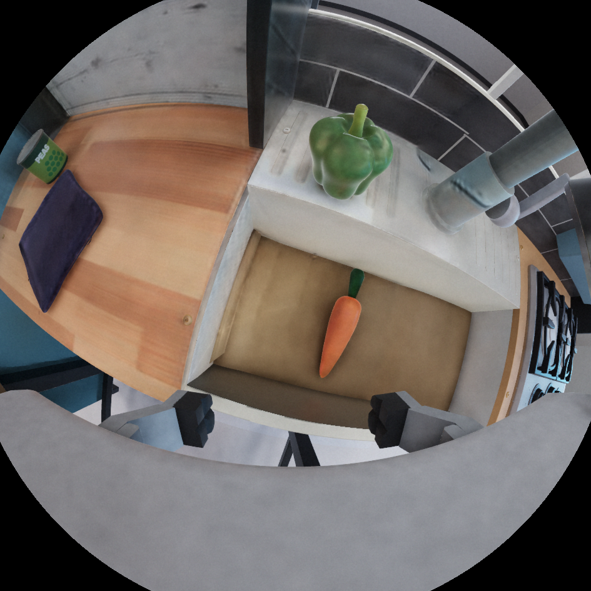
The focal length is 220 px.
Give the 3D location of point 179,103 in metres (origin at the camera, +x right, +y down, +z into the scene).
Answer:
(-0.114, -0.192, 0.143)

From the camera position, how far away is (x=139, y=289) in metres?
0.125

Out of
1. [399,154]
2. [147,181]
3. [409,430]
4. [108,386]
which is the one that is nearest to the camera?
[409,430]

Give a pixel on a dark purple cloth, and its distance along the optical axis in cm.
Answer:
(67, 204), 11.2 cm

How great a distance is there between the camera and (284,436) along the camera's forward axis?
2.050 feet

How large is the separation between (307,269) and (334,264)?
1.27 inches

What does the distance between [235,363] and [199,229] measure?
0.146 meters

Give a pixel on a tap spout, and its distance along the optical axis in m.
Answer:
(505, 172), 0.081 m

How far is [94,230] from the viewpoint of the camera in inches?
4.66

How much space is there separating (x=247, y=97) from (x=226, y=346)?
0.718ft

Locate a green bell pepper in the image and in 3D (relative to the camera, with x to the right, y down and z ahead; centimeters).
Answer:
(354, 166), at (3.0, -6.6, 9.9)

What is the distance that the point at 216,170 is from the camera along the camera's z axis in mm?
140

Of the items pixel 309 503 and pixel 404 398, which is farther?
pixel 404 398

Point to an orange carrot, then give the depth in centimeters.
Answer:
(347,312), 21.6 centimeters

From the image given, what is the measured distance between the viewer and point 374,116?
0.153 m

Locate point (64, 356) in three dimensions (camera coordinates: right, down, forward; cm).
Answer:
(-53.7, 14.0, 30.6)

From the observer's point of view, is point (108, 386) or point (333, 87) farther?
point (108, 386)

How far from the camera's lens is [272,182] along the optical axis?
144 mm

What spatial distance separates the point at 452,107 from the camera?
10.6cm

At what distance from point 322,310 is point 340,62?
0.246m

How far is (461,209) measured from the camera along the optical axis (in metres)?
0.130
